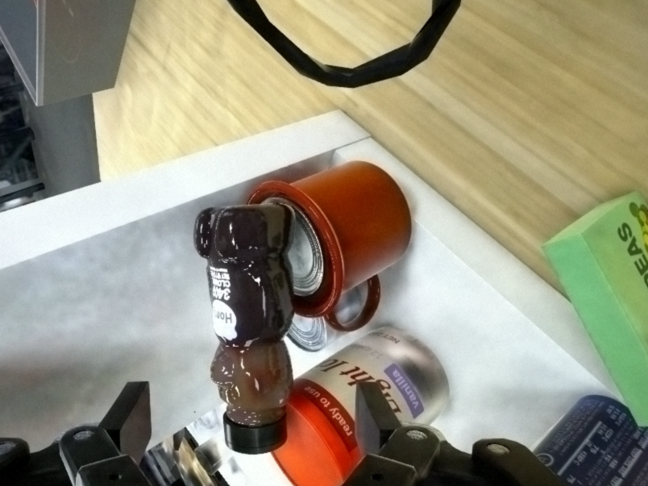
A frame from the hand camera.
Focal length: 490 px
The remaining forward travel before the fingers are even with the red container near column 355, row 193 is 13.3 cm.
In the wrist camera view, aligning the jaws with the spot at pixel column 352, row 160 takes a move of 6.9 cm to the right and 9.6 cm up.
In the wrist camera view, aligning the jaws with the dark brown bottle near column 260, row 262 takes a move of 0.3 cm to the right and 3.6 cm up.
The gap from the gripper tips to the spot at pixel column 646, row 363 is around 17.5 cm.
The dark brown bottle near column 260, row 262 has a depth from the camera of 26.9 cm.
